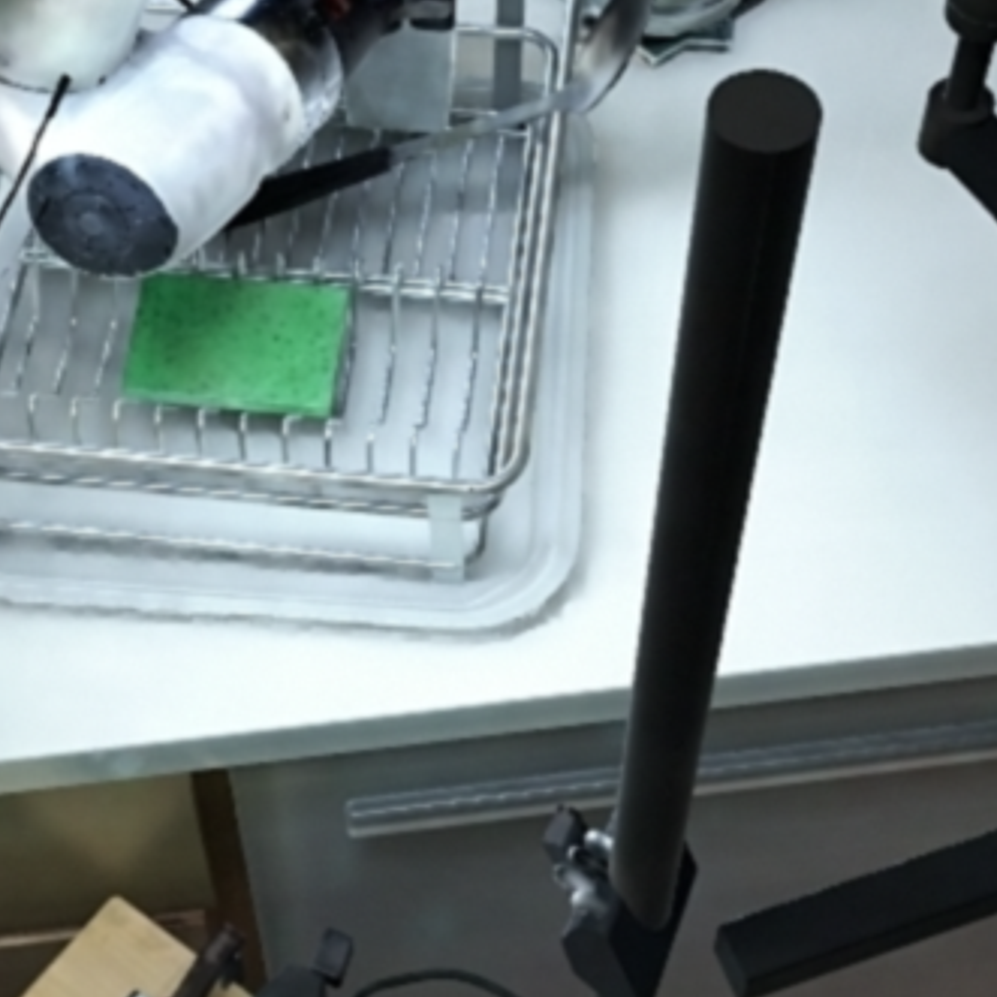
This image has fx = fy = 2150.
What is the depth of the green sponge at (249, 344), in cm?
120.8
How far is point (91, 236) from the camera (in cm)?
99.2
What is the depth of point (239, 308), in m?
1.212
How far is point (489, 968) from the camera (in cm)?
149.3
